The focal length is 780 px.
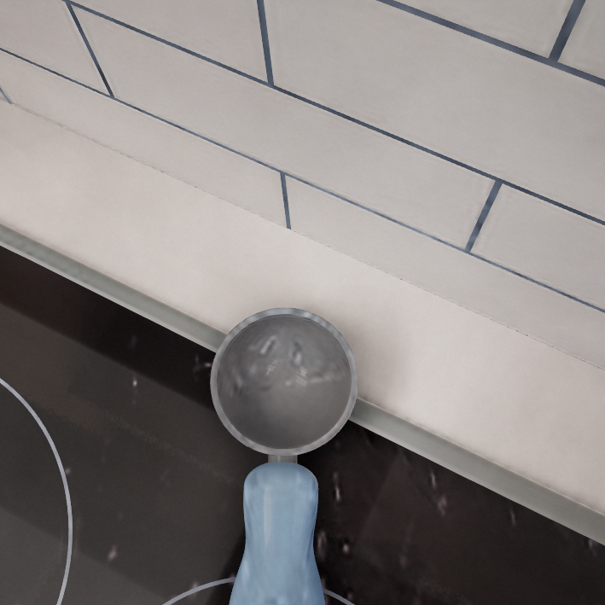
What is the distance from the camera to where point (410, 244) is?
0.198 m

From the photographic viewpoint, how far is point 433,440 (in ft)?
0.667

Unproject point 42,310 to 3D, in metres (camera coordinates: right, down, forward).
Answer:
(-0.073, 0.002, 0.218)

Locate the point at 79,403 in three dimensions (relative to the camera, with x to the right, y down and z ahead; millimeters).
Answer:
(-60, 27, 210)

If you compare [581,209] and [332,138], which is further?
[332,138]

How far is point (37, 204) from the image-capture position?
9.18 inches

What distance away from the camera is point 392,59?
0.431 feet

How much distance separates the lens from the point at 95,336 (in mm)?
215

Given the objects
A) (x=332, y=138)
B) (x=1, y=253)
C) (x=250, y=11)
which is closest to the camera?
(x=250, y=11)

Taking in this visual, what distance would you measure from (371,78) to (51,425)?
0.128m

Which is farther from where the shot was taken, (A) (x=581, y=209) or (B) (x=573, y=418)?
(B) (x=573, y=418)

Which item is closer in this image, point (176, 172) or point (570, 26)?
point (570, 26)

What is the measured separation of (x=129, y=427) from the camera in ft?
0.680

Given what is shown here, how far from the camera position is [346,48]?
0.442 feet

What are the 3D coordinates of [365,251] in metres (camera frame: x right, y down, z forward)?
(0.017, -0.014, 0.216)

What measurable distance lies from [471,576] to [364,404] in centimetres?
4.9

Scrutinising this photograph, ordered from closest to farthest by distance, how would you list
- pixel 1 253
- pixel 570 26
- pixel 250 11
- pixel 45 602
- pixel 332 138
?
pixel 570 26 → pixel 250 11 → pixel 332 138 → pixel 45 602 → pixel 1 253

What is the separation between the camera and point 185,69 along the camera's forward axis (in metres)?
0.169

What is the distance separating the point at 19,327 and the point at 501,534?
0.140 metres

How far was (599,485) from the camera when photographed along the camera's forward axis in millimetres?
202

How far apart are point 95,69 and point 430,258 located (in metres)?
0.096

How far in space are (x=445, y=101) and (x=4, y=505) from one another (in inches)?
5.91

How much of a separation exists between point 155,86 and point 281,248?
6.2 cm
